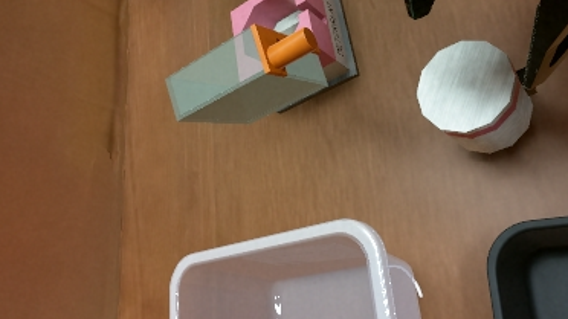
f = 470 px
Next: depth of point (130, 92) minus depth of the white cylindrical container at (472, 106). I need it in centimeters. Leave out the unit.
37.6
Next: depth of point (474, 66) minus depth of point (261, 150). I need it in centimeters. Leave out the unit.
-20.2
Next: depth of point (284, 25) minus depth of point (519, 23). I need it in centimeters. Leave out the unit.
11.2
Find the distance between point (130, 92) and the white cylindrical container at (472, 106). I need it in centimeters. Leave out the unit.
50.1
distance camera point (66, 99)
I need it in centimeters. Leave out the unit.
59.2
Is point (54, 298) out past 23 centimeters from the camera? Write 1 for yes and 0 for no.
1
